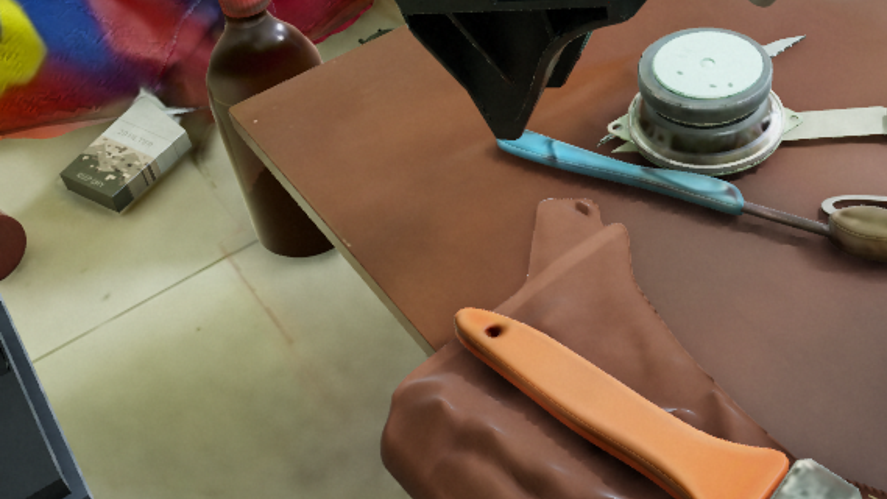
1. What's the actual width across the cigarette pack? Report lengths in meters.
0.092 m.
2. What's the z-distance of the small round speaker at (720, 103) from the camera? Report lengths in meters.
0.493 m.
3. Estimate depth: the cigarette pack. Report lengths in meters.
0.860 m.
